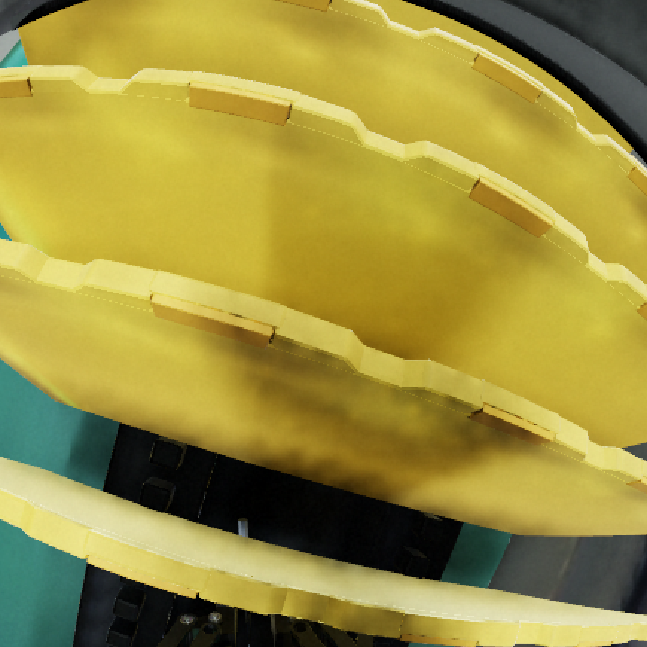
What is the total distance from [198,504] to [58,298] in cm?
11.4

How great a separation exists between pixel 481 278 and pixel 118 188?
0.237ft

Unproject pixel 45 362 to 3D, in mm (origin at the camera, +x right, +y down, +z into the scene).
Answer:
(-65, 6, 78)

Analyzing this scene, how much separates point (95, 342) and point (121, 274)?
2.3 cm

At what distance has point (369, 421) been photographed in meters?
0.064

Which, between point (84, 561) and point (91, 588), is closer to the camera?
point (91, 588)

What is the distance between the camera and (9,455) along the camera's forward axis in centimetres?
13.8

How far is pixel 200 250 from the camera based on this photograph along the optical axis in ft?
0.281

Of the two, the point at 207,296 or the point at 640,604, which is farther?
the point at 640,604

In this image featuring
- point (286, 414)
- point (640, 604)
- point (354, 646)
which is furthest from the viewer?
point (640, 604)

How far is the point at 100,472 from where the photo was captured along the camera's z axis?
14.7cm

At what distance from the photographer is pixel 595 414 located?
10.5cm

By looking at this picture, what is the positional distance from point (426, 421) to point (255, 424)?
4.1cm

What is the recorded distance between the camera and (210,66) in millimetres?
76

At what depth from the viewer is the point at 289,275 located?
0.290ft

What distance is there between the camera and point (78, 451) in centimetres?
14.7

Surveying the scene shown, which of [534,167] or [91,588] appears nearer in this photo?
[534,167]

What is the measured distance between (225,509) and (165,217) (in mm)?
127

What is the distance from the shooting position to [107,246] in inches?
3.47

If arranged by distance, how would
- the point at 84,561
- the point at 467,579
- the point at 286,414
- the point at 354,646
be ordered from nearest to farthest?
the point at 286,414, the point at 354,646, the point at 84,561, the point at 467,579

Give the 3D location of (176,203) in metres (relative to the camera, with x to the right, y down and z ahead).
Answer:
(-0.027, -0.025, 0.073)

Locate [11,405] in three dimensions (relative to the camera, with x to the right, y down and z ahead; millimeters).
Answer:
(-145, 32, 143)

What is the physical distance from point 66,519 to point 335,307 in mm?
73
